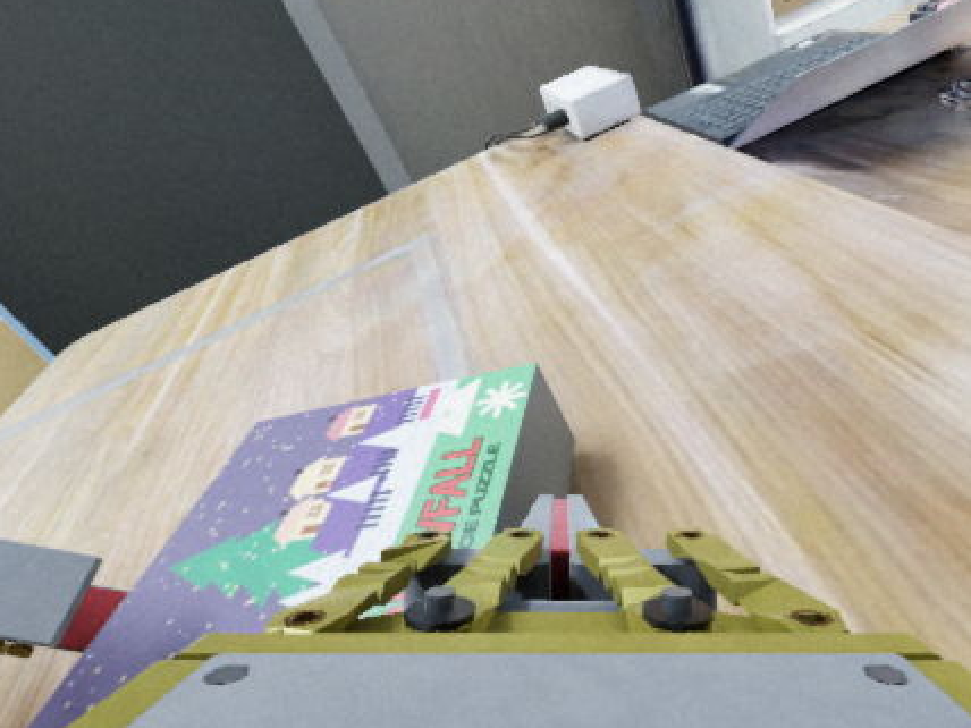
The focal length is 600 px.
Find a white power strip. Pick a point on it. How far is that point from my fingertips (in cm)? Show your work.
Where the fingertips would meet: pixel (560, 535), depth ≈ 19.2 cm
White power strip: pixel (609, 91), depth ≈ 63.4 cm
Forward = object depth - fingertip depth = 63.4 - 19.2 = 44.2 cm
Right of the fingertips ≈ 5.0 cm
Down from the fingertips ≈ -30.3 cm
Straight-line distance = √(forward² + right² + down²) = √(44.2² + 5.0² + (-30.3)²) = 53.8 cm
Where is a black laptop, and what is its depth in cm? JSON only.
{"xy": [722, 114], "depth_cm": 67.3}
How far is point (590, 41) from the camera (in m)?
1.886
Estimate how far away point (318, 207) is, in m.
1.844
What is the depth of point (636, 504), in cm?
23.9
